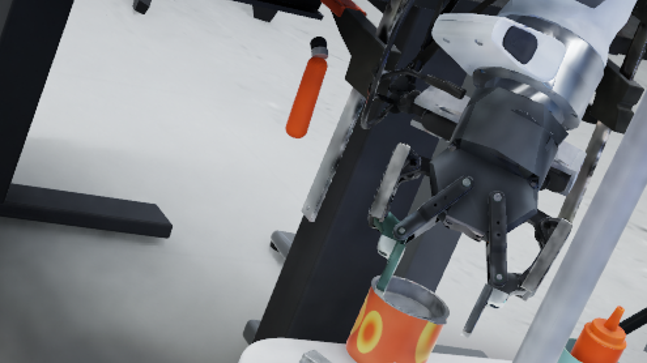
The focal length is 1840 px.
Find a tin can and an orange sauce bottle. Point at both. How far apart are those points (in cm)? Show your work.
Tin can: pixel (391, 334), depth ≈ 139.7 cm
Orange sauce bottle: pixel (582, 353), depth ≈ 137.3 cm
Offset in the image plane ≈ 14.2 cm
Depth offset = 139.7 - 137.3 = 2.4 cm
Total distance = √(offset in the image plane² + depth offset²) = √(14.2² + 2.4²) = 14.4 cm
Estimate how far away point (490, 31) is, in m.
1.280
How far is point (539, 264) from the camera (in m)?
1.303
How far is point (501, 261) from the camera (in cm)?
130.5
